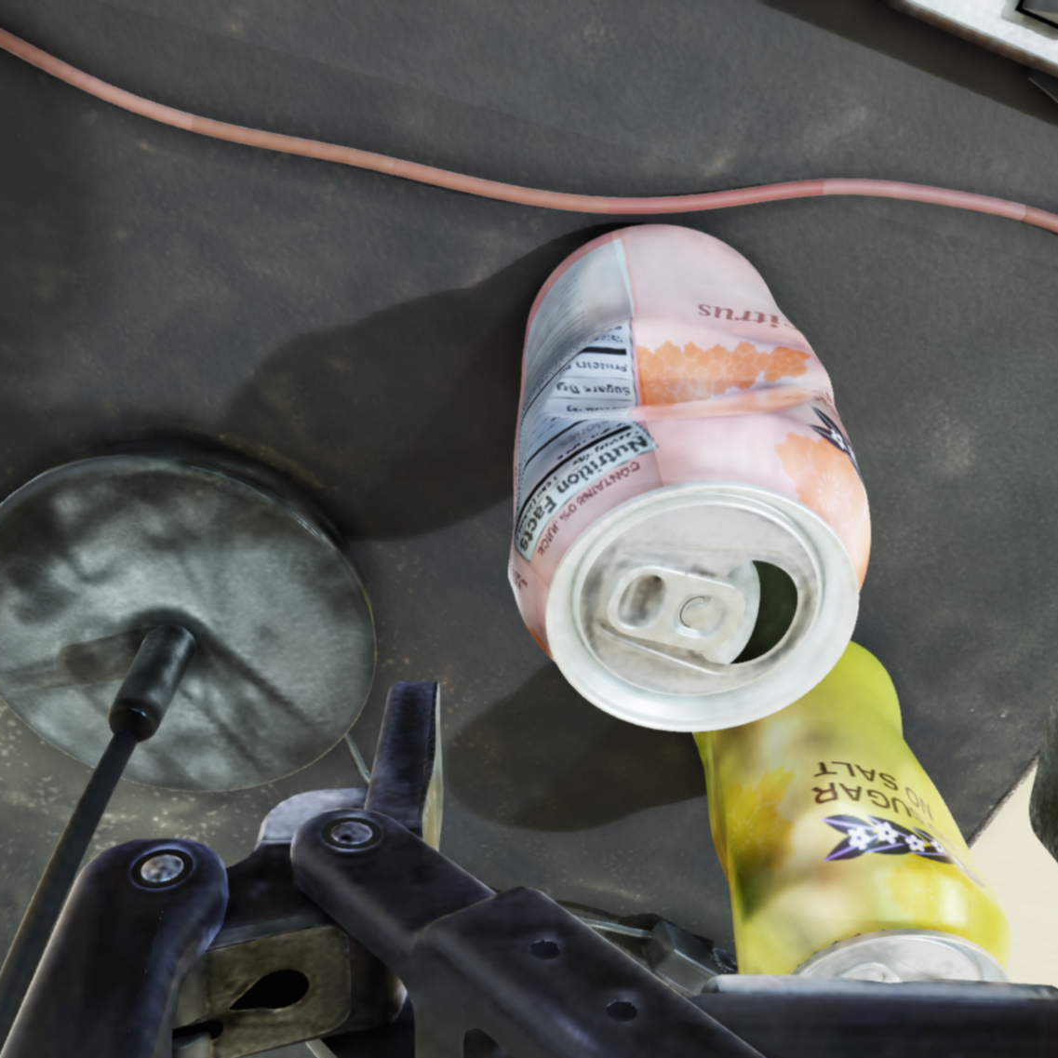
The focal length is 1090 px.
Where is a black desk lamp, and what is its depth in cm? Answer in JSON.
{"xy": [92, 643], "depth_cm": 32.2}
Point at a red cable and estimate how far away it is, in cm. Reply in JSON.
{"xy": [25, 47], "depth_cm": 24.8}
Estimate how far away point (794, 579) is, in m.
0.19
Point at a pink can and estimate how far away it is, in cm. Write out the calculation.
Location: (741, 465)
Edges: (513, 470), (864, 487)
Apparent span = √((864 - 513)² + (487 - 470)²) = 351 px
Physical span ≈ 6.2 cm
Distance = focal length · physical span / apparent span = 1090 · 6.2 / 351 = 19.3 cm
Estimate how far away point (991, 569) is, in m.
0.32
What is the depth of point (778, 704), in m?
0.20
